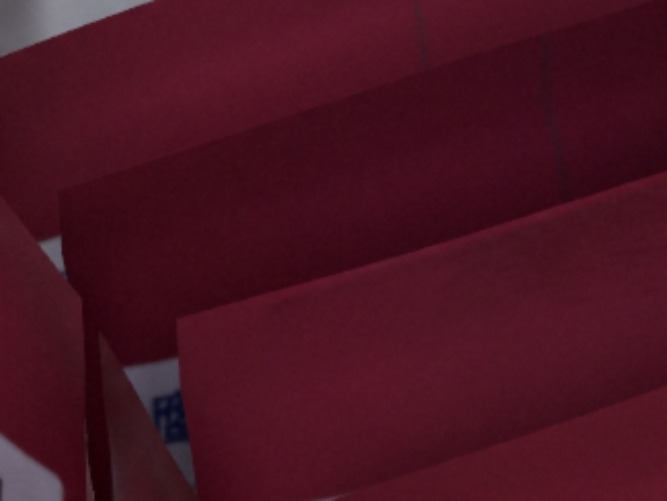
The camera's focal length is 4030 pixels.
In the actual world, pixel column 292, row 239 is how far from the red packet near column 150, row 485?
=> roughly 50 millimeters
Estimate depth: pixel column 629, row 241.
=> roughly 427 millimeters
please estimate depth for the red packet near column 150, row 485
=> roughly 399 millimeters
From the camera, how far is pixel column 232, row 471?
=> roughly 414 millimeters
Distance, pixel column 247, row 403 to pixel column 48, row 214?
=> roughly 56 millimeters
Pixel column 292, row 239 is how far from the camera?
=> roughly 441 millimeters
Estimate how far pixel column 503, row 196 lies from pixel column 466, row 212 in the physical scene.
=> roughly 5 millimeters
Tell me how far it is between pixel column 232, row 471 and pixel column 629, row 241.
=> roughly 50 millimeters
